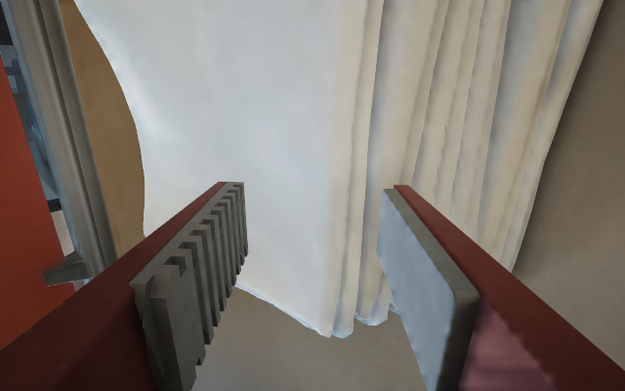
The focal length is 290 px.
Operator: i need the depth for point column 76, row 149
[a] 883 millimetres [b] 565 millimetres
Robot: b
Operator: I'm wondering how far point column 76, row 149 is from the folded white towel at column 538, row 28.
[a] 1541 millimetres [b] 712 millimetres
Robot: b
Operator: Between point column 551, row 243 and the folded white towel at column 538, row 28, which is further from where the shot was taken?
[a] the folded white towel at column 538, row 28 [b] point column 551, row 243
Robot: b
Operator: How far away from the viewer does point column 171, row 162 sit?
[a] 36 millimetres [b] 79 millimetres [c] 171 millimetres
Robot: c
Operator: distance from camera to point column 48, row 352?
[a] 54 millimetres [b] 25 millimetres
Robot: b
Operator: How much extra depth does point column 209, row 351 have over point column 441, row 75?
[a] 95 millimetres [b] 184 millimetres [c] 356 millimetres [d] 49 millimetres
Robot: c
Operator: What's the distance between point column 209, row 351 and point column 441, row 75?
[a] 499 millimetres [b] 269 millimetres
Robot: a
